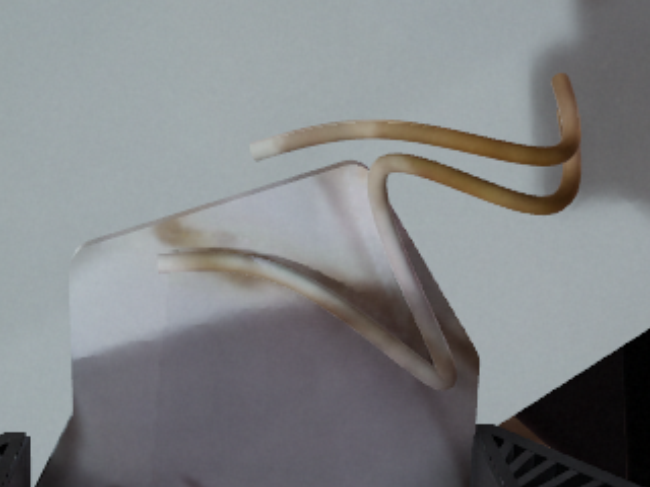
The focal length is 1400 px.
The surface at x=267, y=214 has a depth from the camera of 6.2 inches.
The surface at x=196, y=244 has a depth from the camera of 6.2 inches.
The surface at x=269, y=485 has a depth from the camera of 6.5 inches.
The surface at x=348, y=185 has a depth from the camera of 6.2 inches.
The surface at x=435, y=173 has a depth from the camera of 6.0 inches.
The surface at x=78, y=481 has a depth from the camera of 6.4 inches.
